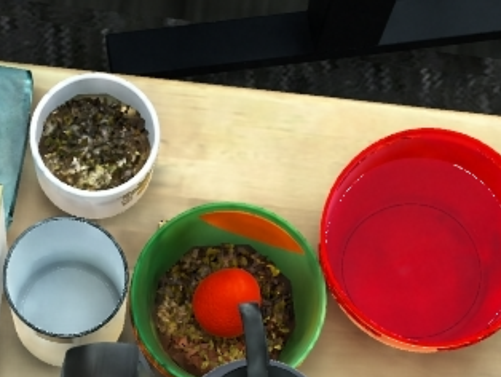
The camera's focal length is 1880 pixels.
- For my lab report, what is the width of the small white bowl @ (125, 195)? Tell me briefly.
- Around 0.080m across.
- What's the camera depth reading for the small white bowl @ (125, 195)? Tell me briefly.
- The small white bowl @ (125, 195) sits about 1.178m away.
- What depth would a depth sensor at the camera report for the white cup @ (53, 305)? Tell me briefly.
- 1.195m or so.
